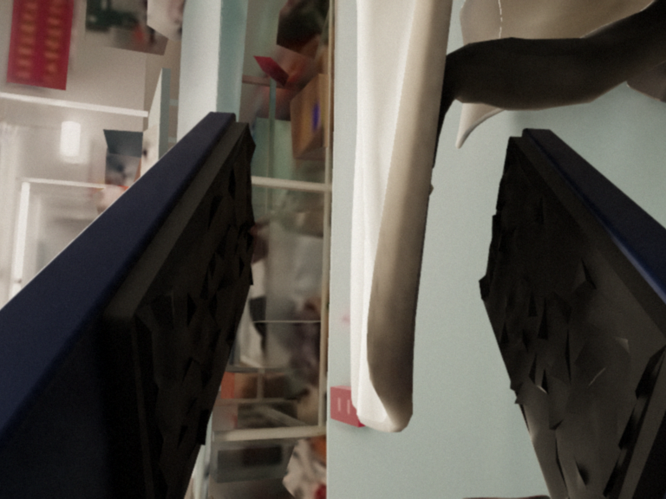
**Question:** I'd like the distance from the camera to point (466,11).
(A) 11 inches (B) 5 inches (C) 3 inches (D) 24 inches
**Answer:** D

**Question:** Need depth of the taupe bag panel @ (416,81) from the camera.
(A) 2 inches (B) 4 inches
**Answer:** A

**Question:** Pick the nearer of point (190,448) and point (479,69).
(A) point (479,69) (B) point (190,448)
**Answer:** B

**Question:** Less than 3 inches from the camera: is that where point (637,55) is?
(A) Yes (B) No
**Answer:** B

**Question:** What's the depth to point (159,329)?
(A) 2 inches (B) 5 inches (C) 3 inches (D) 1 inch
**Answer:** A

**Question:** What's the 3D distance the taupe bag panel @ (416,81) to point (537,17)?
(A) 19 inches (B) 2 inches (C) 9 inches (D) 4 inches
**Answer:** A

**Question:** Give me the depth of point (537,17).
(A) 9 inches (B) 20 inches
**Answer:** B

**Question:** How far away from the viewer does point (562,35) sit?
(A) 17 inches (B) 105 inches (C) 58 inches (D) 32 inches
**Answer:** A

